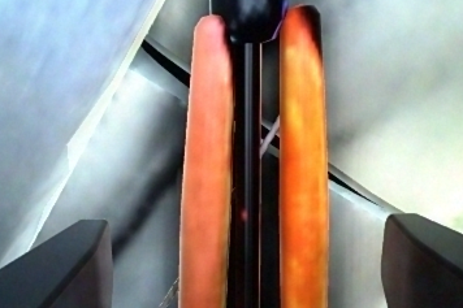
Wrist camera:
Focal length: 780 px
Operator: Question for the scene: gripper goes 3 cm ahead in its facing direction — is point <174, 68> still beyond it? Format: JSON
Robot: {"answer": true}
Operator: Work out how much the end effector should move sideways and vertically to point at point <174, 68>. In cm, please. Format: JSON Positive means left and down.
Robot: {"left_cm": 1.1, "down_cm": -1.6}
